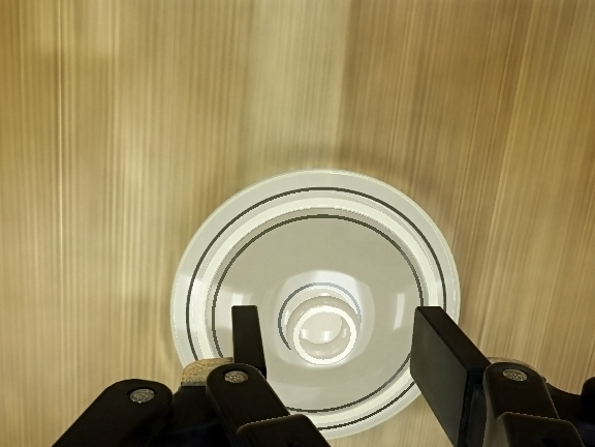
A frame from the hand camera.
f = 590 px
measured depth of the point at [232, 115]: 17.7 centimeters
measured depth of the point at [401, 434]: 21.4 centimeters
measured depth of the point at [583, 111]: 19.0 centimeters
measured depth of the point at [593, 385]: 12.4 centimeters
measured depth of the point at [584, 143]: 19.3 centimeters
